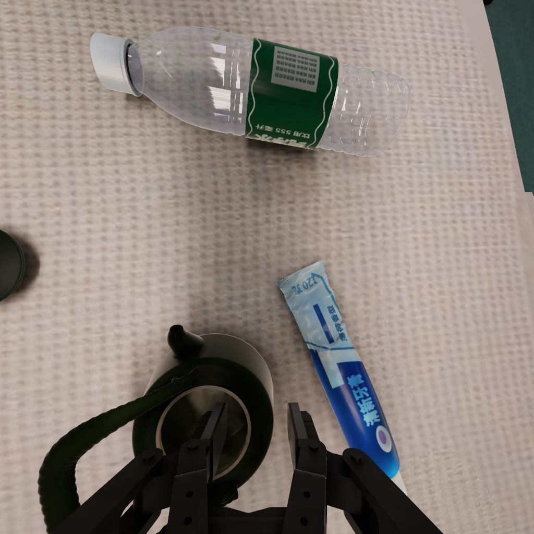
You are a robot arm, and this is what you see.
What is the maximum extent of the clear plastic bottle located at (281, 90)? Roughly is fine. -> 21 cm
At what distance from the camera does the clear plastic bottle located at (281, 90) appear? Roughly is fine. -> 15 cm
